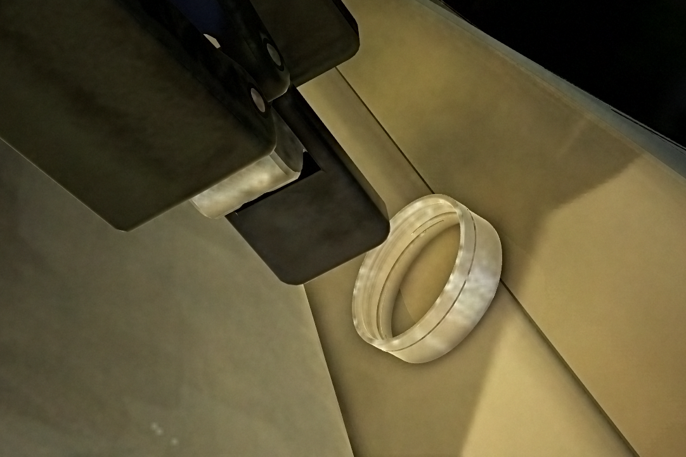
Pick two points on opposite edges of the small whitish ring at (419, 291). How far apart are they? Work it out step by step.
Actual span ≈ 3.2 cm
Endpoints: (380, 349), (473, 213)
Span in pixels = √((473 - 380)² + (349 - 213)²) = 165 px
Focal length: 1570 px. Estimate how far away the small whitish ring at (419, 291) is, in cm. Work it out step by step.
Depth = focal length × actual span / span in pixels = 1570 × 3.2 / 165 = 30.4 cm
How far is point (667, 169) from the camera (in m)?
0.291
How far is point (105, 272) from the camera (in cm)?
30.2
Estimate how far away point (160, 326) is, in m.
0.300
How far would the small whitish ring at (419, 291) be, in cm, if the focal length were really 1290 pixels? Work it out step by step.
Depth = focal length × actual span / span in pixels = 1290 × 3.2 / 165 = 25.0 cm
